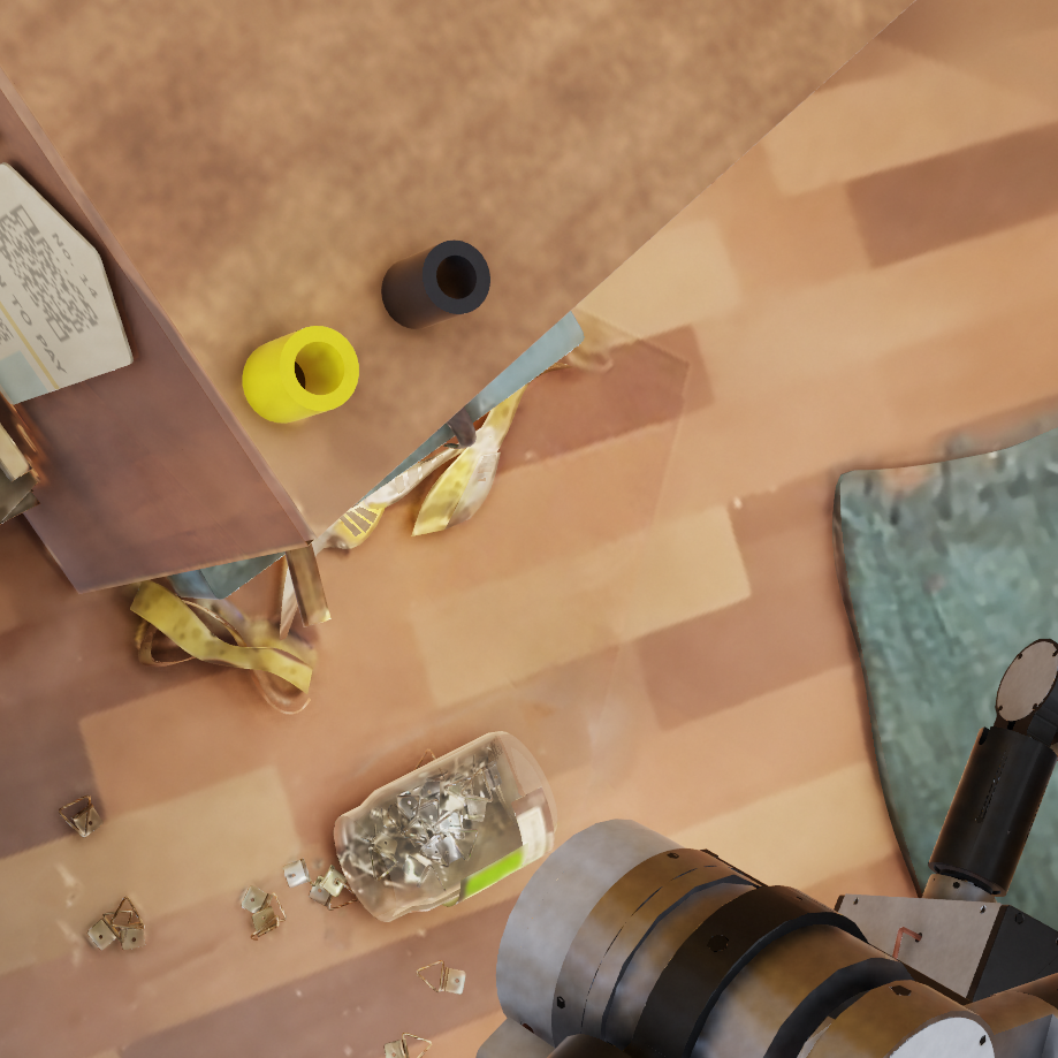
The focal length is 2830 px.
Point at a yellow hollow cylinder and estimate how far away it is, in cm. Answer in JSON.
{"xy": [335, 360], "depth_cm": 126.2}
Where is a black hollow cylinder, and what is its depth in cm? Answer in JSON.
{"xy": [444, 289], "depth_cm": 131.6}
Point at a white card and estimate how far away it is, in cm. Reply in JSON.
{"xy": [32, 288], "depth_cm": 137.6}
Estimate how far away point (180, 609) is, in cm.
164.3
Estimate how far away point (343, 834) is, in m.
1.678
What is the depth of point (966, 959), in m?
1.381
